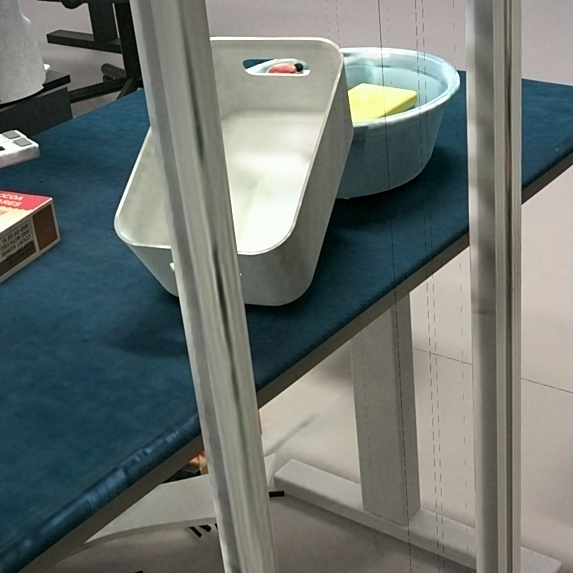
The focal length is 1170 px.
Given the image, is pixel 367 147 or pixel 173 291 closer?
pixel 173 291

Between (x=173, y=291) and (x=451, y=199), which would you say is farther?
(x=451, y=199)

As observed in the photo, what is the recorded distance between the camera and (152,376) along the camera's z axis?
3.102 feet

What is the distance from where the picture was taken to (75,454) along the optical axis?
2.823ft

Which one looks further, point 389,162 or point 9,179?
point 9,179

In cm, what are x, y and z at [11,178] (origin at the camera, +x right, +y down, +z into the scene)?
(-32.1, -12.6, 136.0)

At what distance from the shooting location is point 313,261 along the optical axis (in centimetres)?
102.0

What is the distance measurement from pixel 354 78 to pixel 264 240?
0.359 m

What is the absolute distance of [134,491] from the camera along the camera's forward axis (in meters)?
0.863

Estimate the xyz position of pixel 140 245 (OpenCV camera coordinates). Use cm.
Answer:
(-12.2, -3.4, 97.4)

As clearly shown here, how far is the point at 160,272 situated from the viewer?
101.4cm

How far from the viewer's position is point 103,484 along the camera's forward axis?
2.712ft

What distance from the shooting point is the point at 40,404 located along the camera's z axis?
3.032 feet

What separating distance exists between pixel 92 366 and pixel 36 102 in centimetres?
75.6

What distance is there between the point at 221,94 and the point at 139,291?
21.6 centimetres

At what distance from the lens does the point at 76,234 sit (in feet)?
3.951

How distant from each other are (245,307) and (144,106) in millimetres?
590
